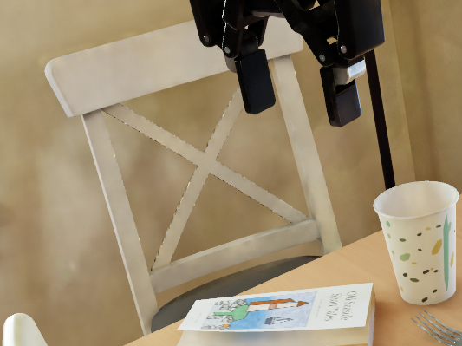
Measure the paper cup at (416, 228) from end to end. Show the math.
Actual span ≈ 13.1 cm
Edges: (416, 182), (416, 304)
Span in pixels = 304 − 182 = 122 px
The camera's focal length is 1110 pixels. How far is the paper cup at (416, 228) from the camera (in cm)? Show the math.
Distance = focal length × actual span ÷ span in pixels = 1110 × 13.1 ÷ 122 = 119.2 cm
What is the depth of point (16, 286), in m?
1.923
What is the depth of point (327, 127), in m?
2.175
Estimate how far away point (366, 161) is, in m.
2.245
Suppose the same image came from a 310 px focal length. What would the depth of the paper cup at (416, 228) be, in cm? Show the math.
Distance = focal length × actual span ÷ span in pixels = 310 × 13.1 ÷ 122 = 33.3 cm
